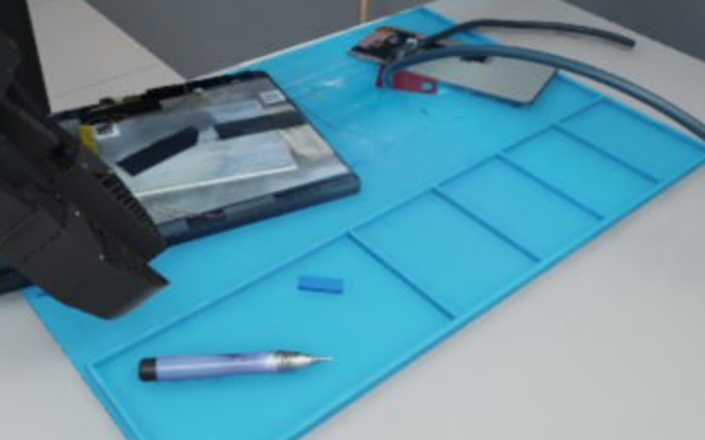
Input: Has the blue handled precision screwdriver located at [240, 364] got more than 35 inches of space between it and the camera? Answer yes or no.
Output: no
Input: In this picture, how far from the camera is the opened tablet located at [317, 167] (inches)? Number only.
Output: 19.5
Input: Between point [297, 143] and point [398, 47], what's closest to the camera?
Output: point [297, 143]
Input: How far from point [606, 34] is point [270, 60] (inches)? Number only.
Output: 11.9
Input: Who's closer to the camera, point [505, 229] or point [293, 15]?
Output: point [505, 229]
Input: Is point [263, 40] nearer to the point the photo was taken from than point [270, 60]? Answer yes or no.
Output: no
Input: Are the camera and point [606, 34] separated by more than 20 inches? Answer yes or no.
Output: yes
